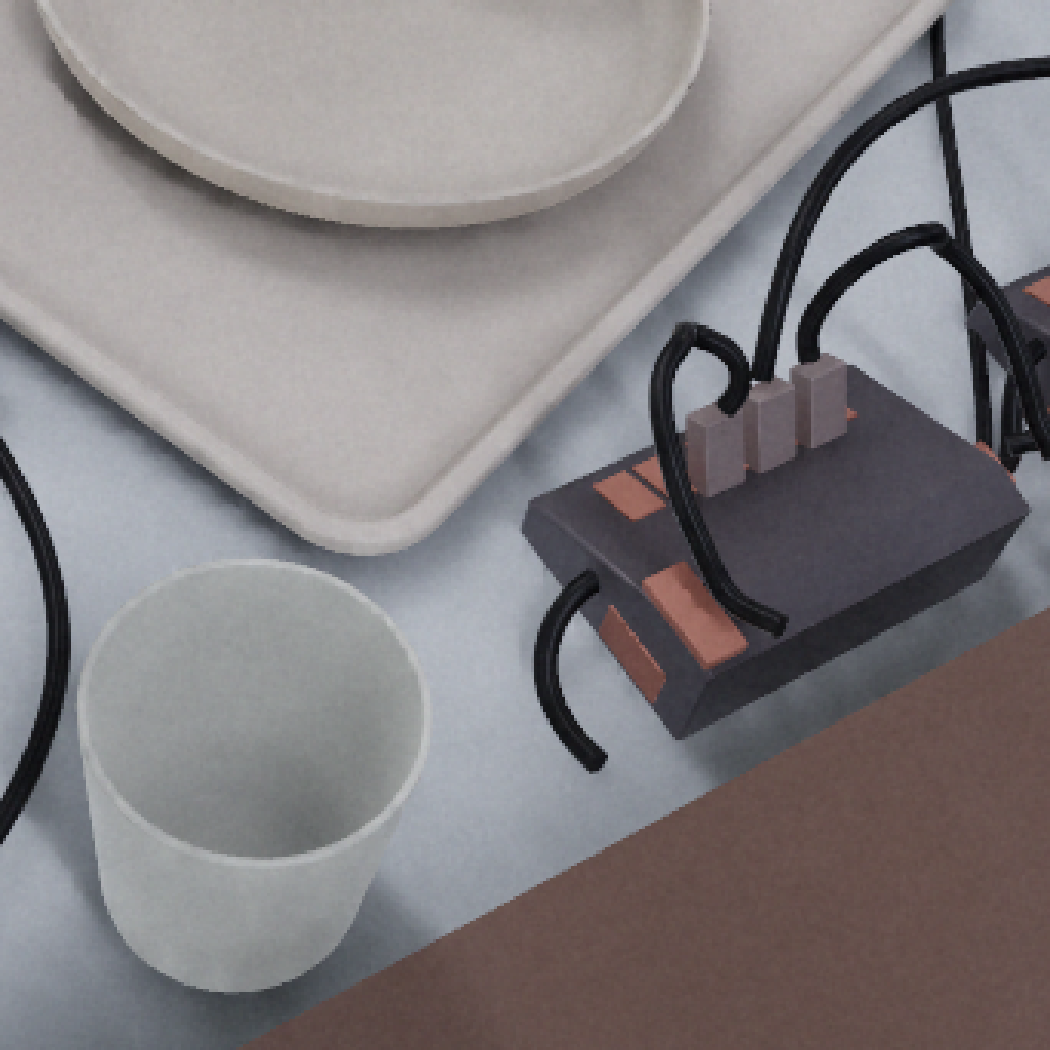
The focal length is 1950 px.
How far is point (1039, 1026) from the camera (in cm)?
34.0
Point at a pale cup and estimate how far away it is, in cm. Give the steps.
Location: (250, 738)
Endpoints: (254, 558), (254, 991)
Size in the image = 991 - 558 = 433 px
True size ≈ 8.7 cm
Depth = focal length × true size / size in the image = 1950 × 8.7 / 433 = 39.2 cm
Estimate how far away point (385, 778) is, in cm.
37.9
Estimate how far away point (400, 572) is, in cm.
46.1
